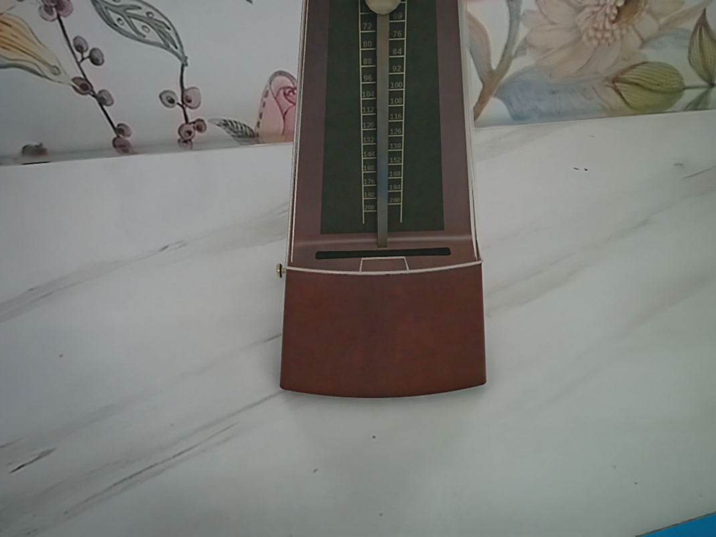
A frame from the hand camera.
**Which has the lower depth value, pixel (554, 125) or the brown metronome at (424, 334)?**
The brown metronome at (424, 334).

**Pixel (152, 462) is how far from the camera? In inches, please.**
9 in.

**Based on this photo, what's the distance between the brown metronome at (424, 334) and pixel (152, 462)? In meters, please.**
0.12 m.

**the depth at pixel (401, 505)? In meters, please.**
0.21 m.

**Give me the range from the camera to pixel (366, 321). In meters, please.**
0.22 m.

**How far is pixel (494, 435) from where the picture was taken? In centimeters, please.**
23 cm.

